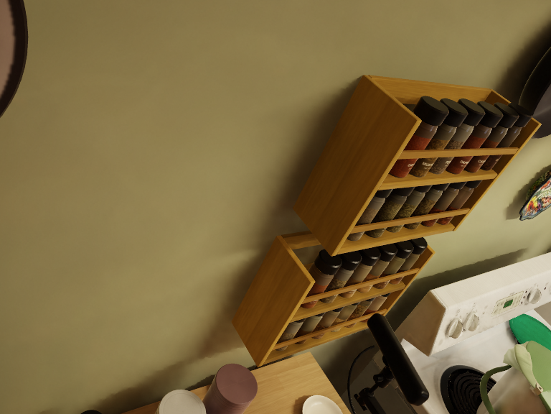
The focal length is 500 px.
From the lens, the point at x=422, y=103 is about 64 cm away.
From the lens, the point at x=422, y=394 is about 76 cm away.
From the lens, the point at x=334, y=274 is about 84 cm away.
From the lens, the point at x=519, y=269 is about 143 cm away.
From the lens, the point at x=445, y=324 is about 119 cm away.
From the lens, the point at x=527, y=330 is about 162 cm away.
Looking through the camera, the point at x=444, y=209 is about 86 cm away.
